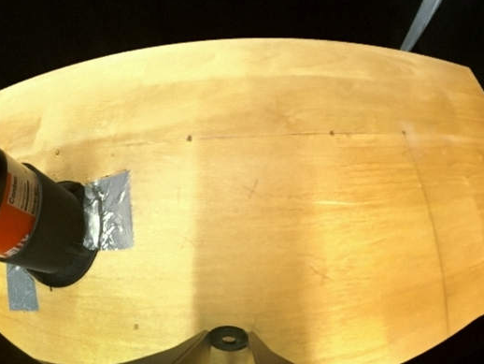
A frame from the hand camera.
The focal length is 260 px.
Along the direction of approach, how far does the black round holder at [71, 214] lie ahead of the tips (millimeters)? Answer in a sentence.
I'd say 81 millimetres.
In image space from the wrist cam, does the gripper go up or down toward the black round holder? Answer in a sentence.
Go up to aim at the black round holder.
If the gripper were to line up with the black round holder, would it shift left or right? Tell me briefly.
Looks like left.
